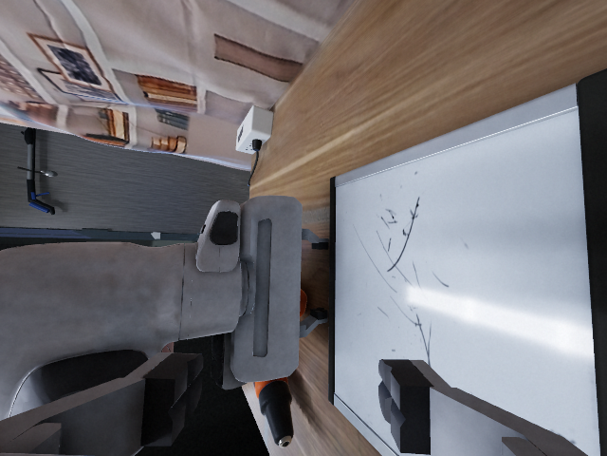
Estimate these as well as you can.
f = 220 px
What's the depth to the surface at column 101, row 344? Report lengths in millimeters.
149
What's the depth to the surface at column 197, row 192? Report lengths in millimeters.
1668
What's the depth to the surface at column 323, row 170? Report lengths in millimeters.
316
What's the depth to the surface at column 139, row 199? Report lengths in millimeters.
1486
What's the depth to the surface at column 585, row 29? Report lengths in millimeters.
114
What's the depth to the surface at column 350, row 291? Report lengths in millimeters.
243
